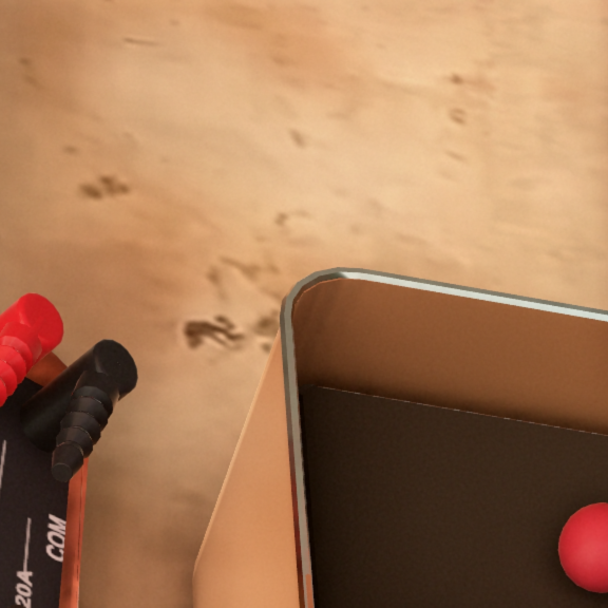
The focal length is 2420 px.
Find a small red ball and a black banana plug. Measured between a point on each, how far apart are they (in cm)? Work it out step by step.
Small red ball: at (599, 534), depth ≈ 42.0 cm
Black banana plug: at (46, 424), depth ≈ 43.9 cm
Gap in the image plane ≈ 9.9 cm
Depth gap = 43.9 − 42.0 = 1.9 cm
Distance = √(gap in the image plane² + depth gap²) = √(9.9² + 1.9²) = 10.1 cm
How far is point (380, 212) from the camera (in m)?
0.57
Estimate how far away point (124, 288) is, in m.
0.53
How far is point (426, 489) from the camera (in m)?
0.43
